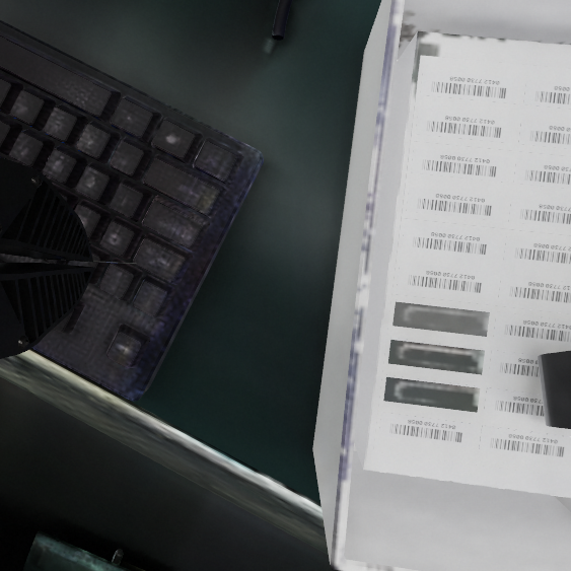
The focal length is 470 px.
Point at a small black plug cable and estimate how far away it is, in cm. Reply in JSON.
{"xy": [283, 14], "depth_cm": 24.6}
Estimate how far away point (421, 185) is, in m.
0.20
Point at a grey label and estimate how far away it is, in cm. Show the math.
Pixel: (444, 359)
Opposite edges: (389, 351), (483, 362)
Apparent span = √((483 − 389)² + (362 − 351)²) = 95 px
Actual span ≈ 4.0 cm
Depth = focal length × actual span / apparent span = 470 × 4.0 / 95 = 19.8 cm
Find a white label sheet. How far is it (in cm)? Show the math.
Pixel: (501, 197)
Opposite edges: (474, 464), (521, 63)
Apparent span = √((521 − 474)² + (464 − 63)²) = 404 px
Actual span ≈ 17.2 cm
Depth = focal length × actual span / apparent span = 470 × 17.2 / 404 = 20.0 cm
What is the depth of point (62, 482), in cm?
27.4
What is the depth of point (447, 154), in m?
0.20
